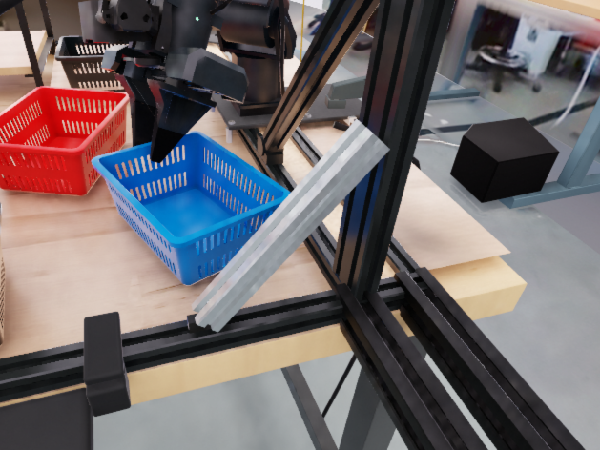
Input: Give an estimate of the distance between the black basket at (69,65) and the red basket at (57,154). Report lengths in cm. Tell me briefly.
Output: Roughly 28.8 centimetres.
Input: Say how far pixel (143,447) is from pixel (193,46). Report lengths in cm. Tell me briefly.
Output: I'd say 91.6 centimetres.
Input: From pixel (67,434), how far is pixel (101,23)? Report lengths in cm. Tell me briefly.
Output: About 30.0 centimetres, straight-line.
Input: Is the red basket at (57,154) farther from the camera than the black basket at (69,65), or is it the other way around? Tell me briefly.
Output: The black basket is deeper.
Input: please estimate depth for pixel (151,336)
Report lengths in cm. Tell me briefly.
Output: Looks like 30.1 centimetres.
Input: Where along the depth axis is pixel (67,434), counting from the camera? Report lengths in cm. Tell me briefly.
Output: Depth: 24.7 centimetres.
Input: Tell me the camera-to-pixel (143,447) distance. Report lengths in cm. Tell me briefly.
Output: The camera is 98.1 centimetres from pixel (143,447).
